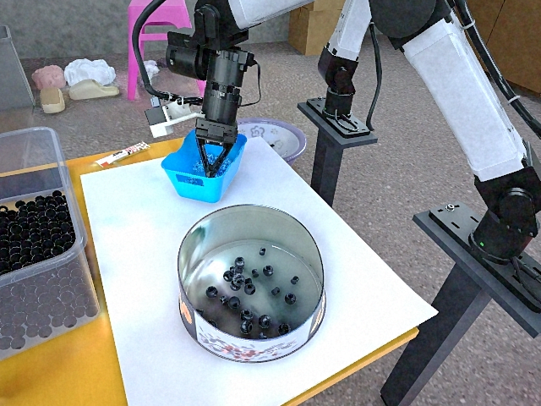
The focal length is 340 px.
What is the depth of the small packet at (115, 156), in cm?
69.3
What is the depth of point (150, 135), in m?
1.706
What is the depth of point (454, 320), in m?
0.555
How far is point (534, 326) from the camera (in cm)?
41.0
